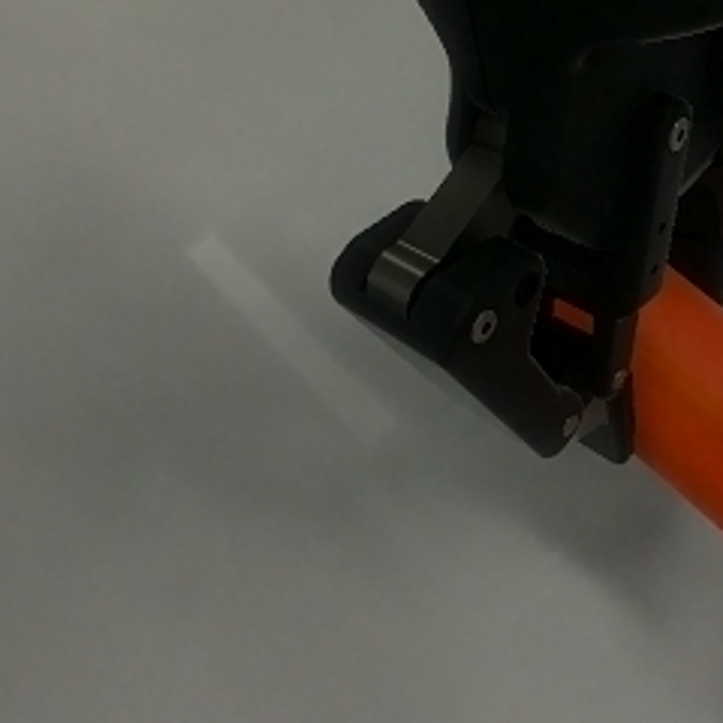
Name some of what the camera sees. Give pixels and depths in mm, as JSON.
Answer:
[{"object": "orange cylinder", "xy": [709, 402], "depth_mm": 166}]

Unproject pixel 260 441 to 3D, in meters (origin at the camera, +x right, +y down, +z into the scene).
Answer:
(-0.035, 0.028, 0.292)

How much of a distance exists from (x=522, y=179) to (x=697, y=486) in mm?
107

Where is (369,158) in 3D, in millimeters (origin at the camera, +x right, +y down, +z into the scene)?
(6, -106, 373)

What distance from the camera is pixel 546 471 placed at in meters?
0.261

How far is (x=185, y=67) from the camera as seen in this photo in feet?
1.461

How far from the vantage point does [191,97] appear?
427mm

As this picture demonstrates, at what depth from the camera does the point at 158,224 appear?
371 mm

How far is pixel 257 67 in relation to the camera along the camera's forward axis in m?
0.434

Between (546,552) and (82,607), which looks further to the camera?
(82,607)

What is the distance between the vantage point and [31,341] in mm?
342

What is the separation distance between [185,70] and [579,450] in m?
0.329

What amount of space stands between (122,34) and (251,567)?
1.205 feet

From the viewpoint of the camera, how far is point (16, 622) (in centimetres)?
27.2

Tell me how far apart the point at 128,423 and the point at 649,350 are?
21.1 centimetres

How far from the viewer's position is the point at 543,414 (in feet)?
0.435
